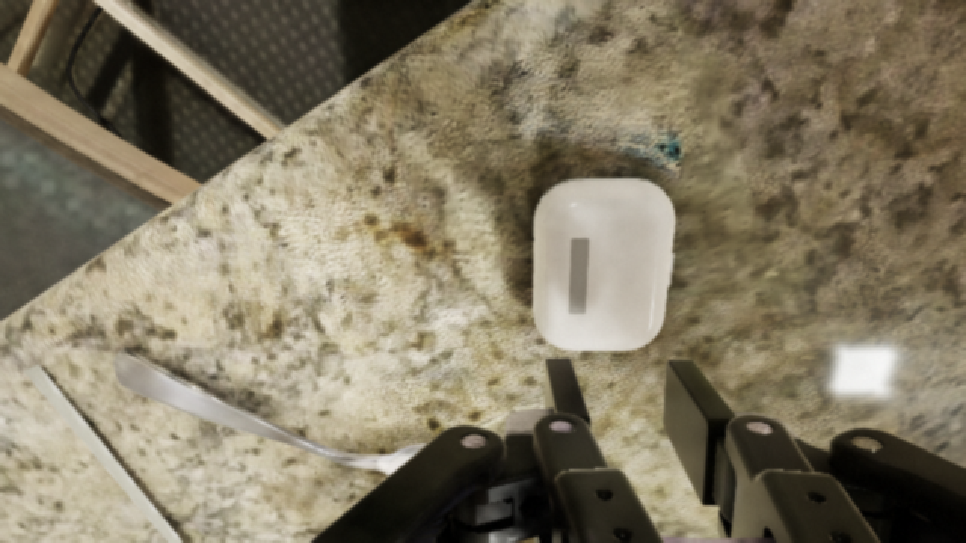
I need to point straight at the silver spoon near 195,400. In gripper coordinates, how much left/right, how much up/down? It's 15.3cm left and 3.0cm down.
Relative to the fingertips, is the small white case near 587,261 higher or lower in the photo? In the photo, the small white case near 587,261 appears higher than the fingertips.
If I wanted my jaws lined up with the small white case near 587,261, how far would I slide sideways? About 0.7cm left, I think.
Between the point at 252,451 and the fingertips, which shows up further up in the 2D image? The fingertips are further up in the 2D image.
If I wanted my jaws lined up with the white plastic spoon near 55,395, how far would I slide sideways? About 21.6cm left, I think.
